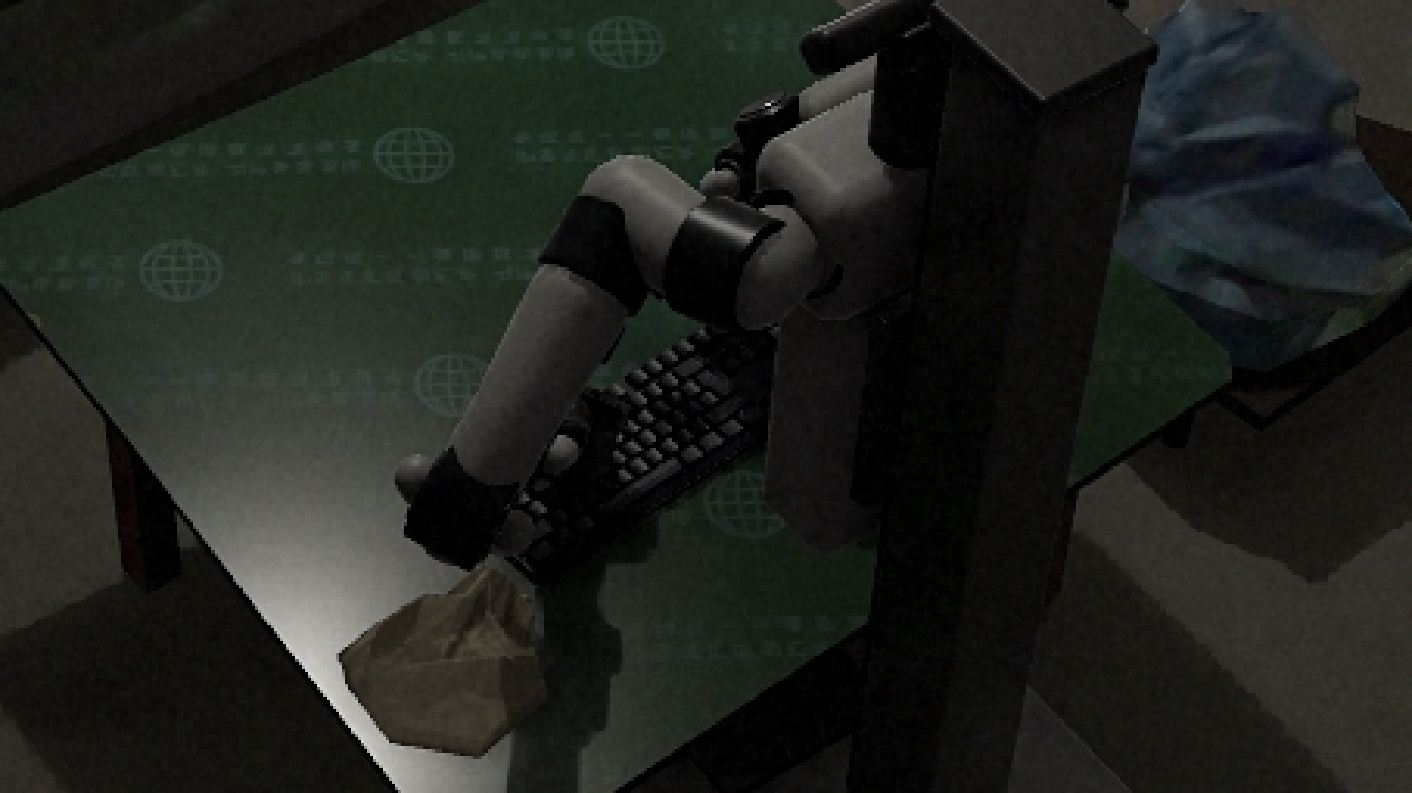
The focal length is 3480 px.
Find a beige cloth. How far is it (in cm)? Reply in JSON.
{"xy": [477, 667], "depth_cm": 303.2}
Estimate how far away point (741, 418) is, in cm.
323.4
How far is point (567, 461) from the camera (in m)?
2.966
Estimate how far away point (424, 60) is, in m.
3.565
